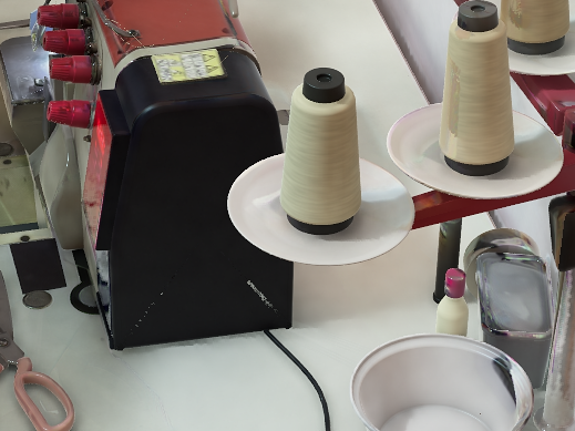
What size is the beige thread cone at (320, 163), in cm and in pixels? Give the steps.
Real size ~ 11.9 cm
Opposite edges: (320, 67), (320, 234)
Size in pixels = 234 - 67 = 167 px
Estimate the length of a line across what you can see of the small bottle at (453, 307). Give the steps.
Real size ~ 5.7 cm
Opposite edges: (451, 334), (456, 268)
Size in pixels = sqrt((456 - 451)**2 + (334 - 268)**2) = 66 px
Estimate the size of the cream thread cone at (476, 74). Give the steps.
Real size ~ 12.8 cm
Opposite edges: (476, 0), (476, 175)
Size in pixels = 175 - 0 = 175 px
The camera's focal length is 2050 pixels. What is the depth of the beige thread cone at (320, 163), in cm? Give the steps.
Depth = focal length * real size / size in pixels = 2050 * 11.9 / 167 = 146.1 cm
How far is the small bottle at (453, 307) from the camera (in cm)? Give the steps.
Depth = focal length * real size / size in pixels = 2050 * 5.7 / 66 = 177.0 cm
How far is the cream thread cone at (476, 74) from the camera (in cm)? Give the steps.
Depth = focal length * real size / size in pixels = 2050 * 12.8 / 175 = 149.9 cm
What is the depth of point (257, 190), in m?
1.443
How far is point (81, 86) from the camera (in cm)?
179.7
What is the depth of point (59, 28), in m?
1.776
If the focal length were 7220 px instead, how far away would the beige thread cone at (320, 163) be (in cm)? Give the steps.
Depth = focal length * real size / size in pixels = 7220 * 11.9 / 167 = 514.5 cm
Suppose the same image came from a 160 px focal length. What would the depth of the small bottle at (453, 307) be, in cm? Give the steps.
Depth = focal length * real size / size in pixels = 160 * 5.7 / 66 = 13.8 cm
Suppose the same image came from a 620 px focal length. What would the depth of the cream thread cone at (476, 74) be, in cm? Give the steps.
Depth = focal length * real size / size in pixels = 620 * 12.8 / 175 = 45.3 cm
